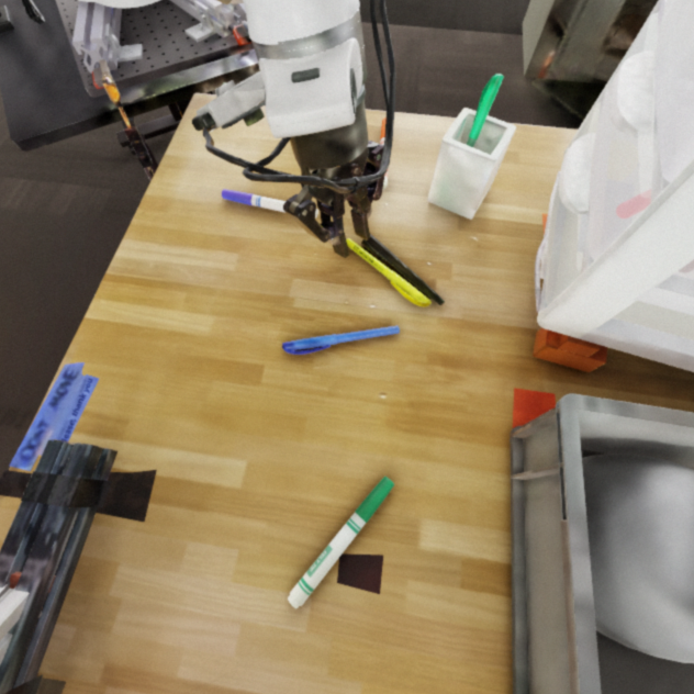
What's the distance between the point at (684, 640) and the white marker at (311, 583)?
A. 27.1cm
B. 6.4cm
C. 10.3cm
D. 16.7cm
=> A. 27.1cm
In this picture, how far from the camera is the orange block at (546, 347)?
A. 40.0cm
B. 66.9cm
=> A. 40.0cm
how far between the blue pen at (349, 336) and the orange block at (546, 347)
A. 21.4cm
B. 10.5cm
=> A. 21.4cm
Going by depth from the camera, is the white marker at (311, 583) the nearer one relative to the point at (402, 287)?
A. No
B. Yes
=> B. Yes
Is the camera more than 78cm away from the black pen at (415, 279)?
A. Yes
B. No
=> B. No
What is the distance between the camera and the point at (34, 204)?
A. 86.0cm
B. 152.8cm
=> B. 152.8cm
